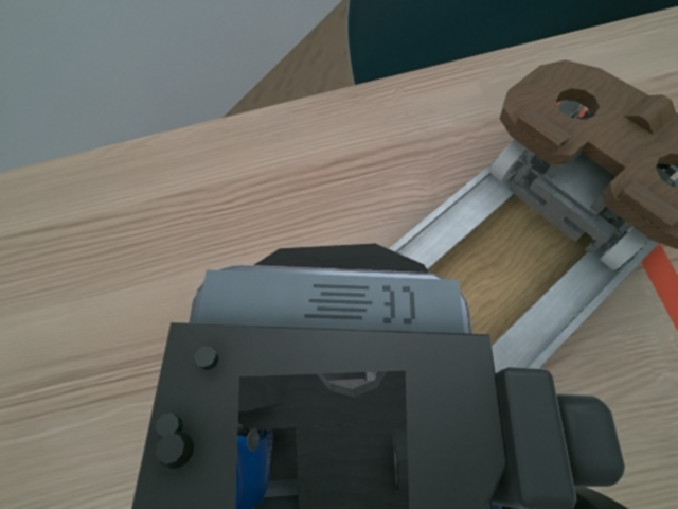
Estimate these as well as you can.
**Question:** How far does point (x=603, y=240) lie from the point of view of this shot (metres)? Leave out the unit.
**Answer:** 0.272

**Question:** The brown slab at (x=614, y=169) vs point (x=182, y=7), which is nearer the lens?
**Answer:** brown slab at (x=614, y=169)

**Question:** Tell me the distance from the viewpoint to point (x=231, y=274). In metres, please. Leave out the unit.
**Answer:** 0.067

**Question:** For this image, is the camera closer to point (x=628, y=304) or not, when compared with point (x=403, y=398)?
**Answer:** no

**Question:** Distance from camera to point (x=405, y=102) minus distance to point (x=547, y=122): what is it (metres)? Leave out the unit.
**Answer:** 0.122

